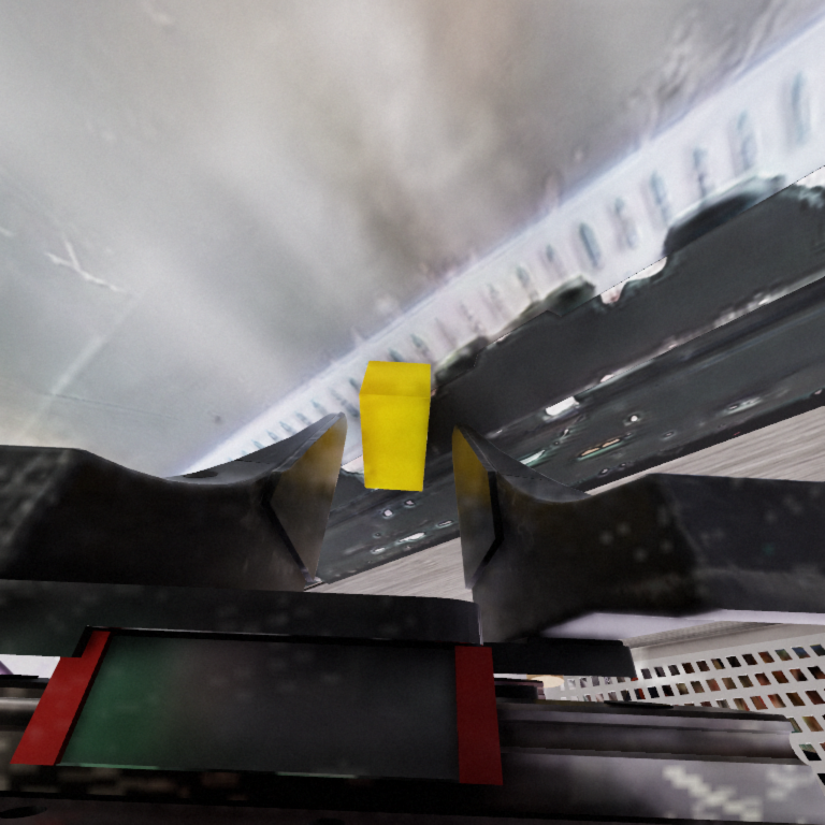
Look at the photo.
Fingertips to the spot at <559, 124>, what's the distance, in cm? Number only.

10

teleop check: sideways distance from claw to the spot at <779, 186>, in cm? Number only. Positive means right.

+11

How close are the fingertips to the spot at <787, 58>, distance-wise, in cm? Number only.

14

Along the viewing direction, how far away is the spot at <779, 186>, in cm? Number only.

10

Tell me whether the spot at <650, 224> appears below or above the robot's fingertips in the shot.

above

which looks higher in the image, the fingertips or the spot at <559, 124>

the spot at <559, 124>

